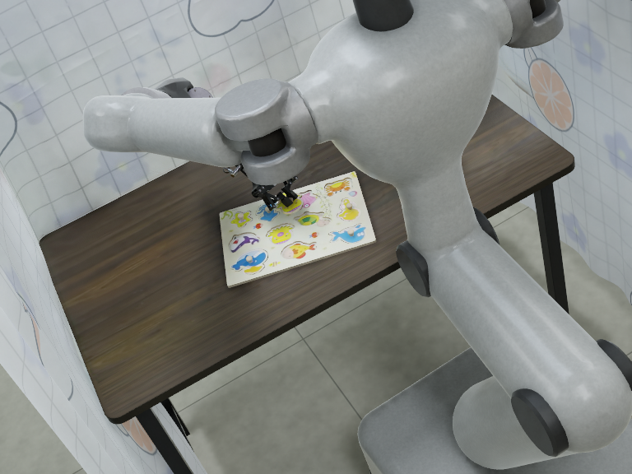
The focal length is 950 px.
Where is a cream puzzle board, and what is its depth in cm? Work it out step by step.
Position in the image: (294, 240)
Endpoints: (223, 250), (366, 206)
Span in the image = sqrt((366 - 223)**2 + (250 - 206)**2) = 150 px
True span ~ 29.9 cm
Distance from the camera = focal length * true span / span in the image = 950 * 29.9 / 150 = 189.4 cm
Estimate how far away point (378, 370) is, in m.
2.530
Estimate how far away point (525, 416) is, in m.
1.418
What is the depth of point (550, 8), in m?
1.426
